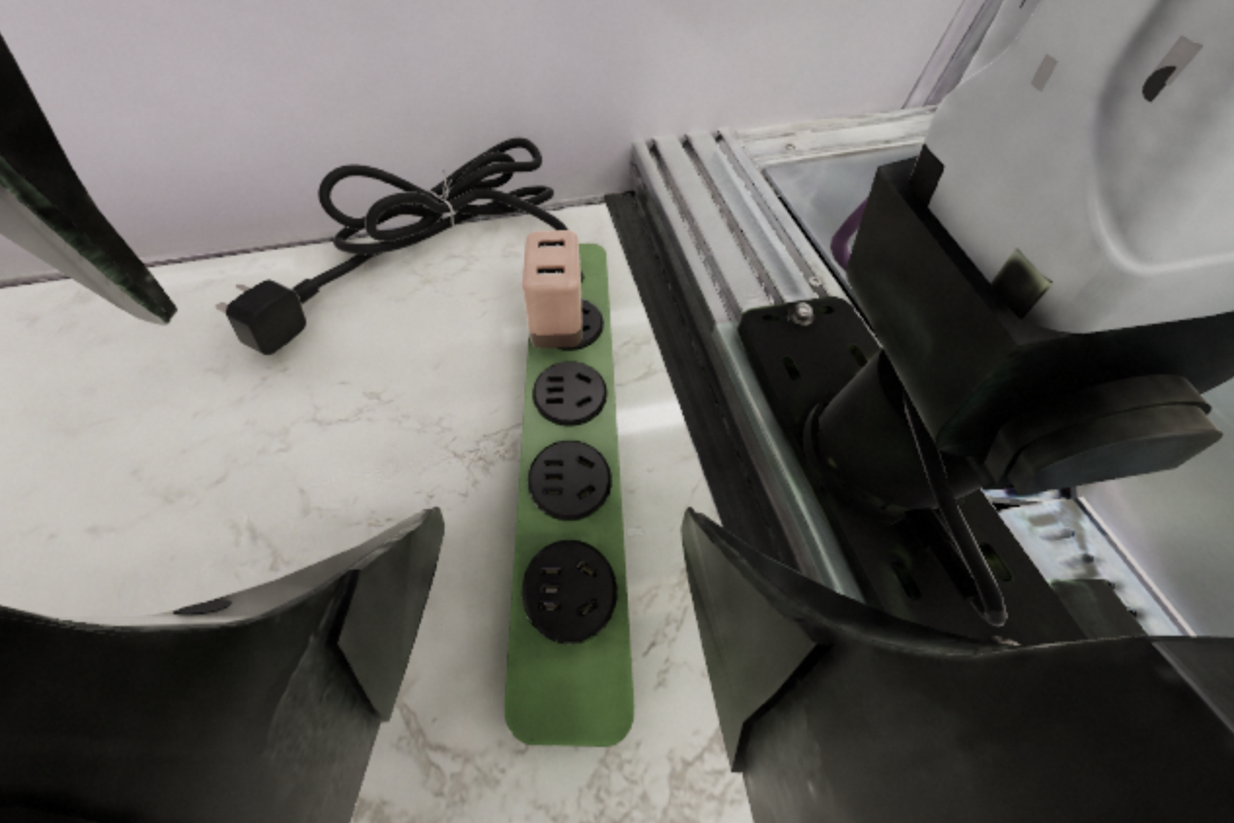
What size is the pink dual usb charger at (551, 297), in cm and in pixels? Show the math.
Actual size ≈ 5.8 cm
Edges: (550, 230), (553, 348)
Size in pixels = √((553 - 550)² + (348 - 230)²) = 118 px
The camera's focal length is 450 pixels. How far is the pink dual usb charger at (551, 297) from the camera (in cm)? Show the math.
Depth = focal length × actual size / size in pixels = 450 × 5.8 / 118 = 22.1 cm
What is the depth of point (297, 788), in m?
0.077
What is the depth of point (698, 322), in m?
0.294
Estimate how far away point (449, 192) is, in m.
0.325
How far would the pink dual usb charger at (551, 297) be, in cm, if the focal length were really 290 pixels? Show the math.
Depth = focal length × actual size / size in pixels = 290 × 5.8 / 118 = 14.3 cm
